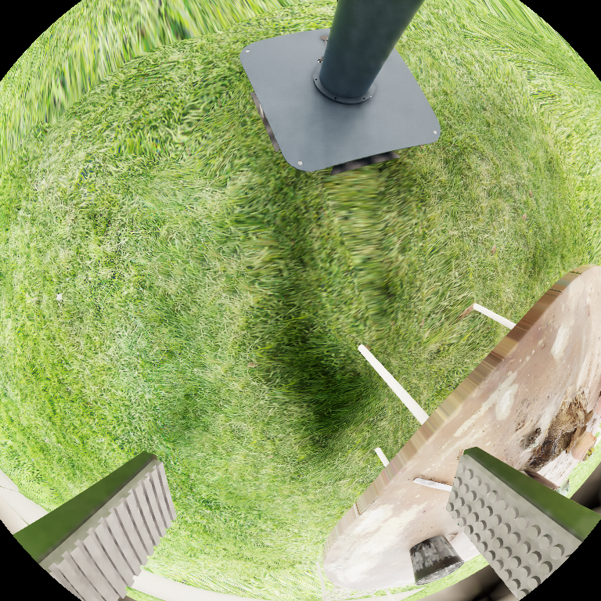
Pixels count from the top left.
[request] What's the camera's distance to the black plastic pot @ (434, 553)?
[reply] 27.9 cm
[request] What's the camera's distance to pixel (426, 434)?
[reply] 28.4 cm
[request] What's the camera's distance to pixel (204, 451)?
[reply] 102.4 cm
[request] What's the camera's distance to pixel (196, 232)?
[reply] 86.0 cm
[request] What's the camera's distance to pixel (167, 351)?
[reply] 91.1 cm
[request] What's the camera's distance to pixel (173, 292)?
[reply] 87.4 cm
